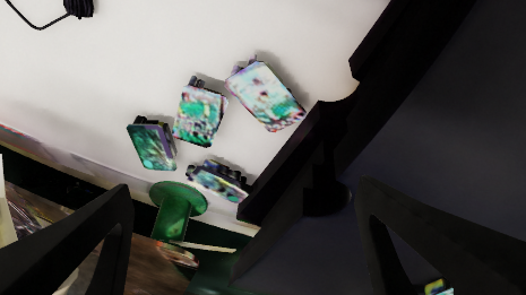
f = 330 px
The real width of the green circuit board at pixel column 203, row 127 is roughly 4 centimetres.
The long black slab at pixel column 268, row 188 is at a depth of 33 centimetres.
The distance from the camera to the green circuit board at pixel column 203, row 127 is 29 centimetres.
